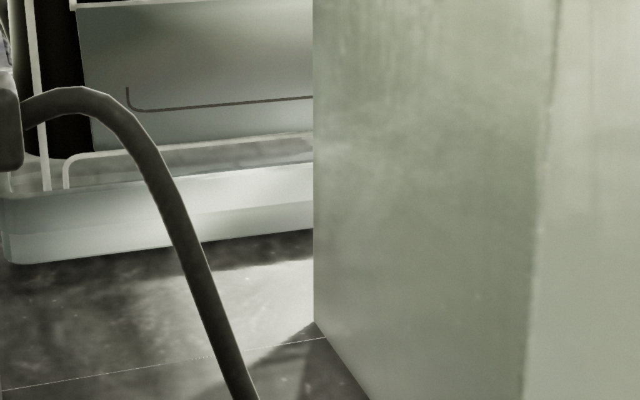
The distance between the camera and the spot at pixel <605, 215> comes out to 31.3 centimeters.
The distance separating the spot at pixel <329, 260> and the spot at pixel <126, 335> is roughly 11.6 centimeters.
In the real scene, the spot at pixel <594, 57> and the spot at pixel <110, 249> are separated by 39.7 centimeters, point to point.
The spot at pixel <385, 359> appears at a camera distance of 44.3 centimeters.
In terms of distance to the camera, between the spot at pixel <126, 335> and the spot at pixel <594, 57> the larger belongs to the spot at pixel <126, 335>.
